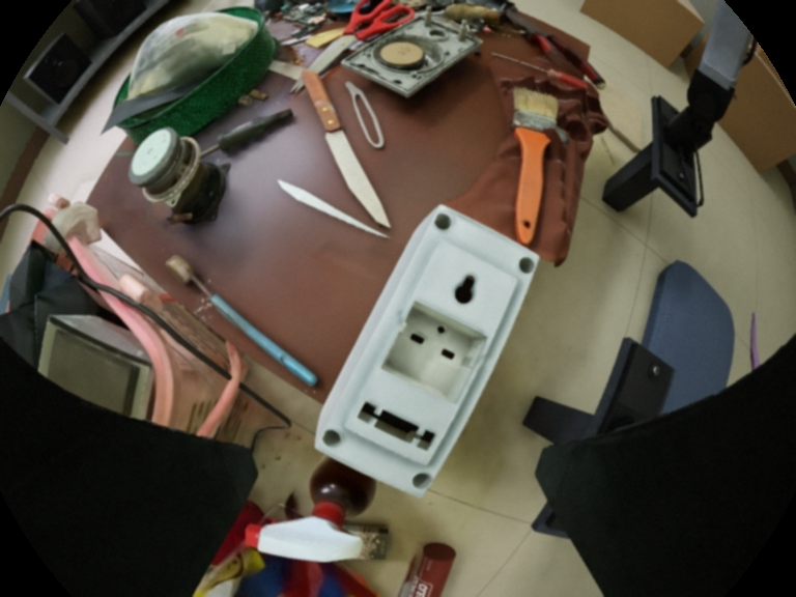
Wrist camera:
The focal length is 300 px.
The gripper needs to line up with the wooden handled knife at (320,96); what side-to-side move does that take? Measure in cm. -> left 8.8 centimeters
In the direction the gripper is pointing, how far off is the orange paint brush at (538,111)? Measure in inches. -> 10.0 inches
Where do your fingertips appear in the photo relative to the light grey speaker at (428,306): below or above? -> below
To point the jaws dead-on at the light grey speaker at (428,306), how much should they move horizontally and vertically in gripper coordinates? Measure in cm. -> right 1.6 centimeters, then up 2.2 centimeters
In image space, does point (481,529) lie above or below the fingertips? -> below
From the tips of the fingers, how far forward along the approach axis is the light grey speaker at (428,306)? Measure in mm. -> 85 millimeters
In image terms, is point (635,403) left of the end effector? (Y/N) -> N
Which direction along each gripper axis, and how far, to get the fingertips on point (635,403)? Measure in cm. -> right 24.6 centimeters, then down 9.6 centimeters, then forward 14.2 centimeters
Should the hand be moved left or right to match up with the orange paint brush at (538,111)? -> right
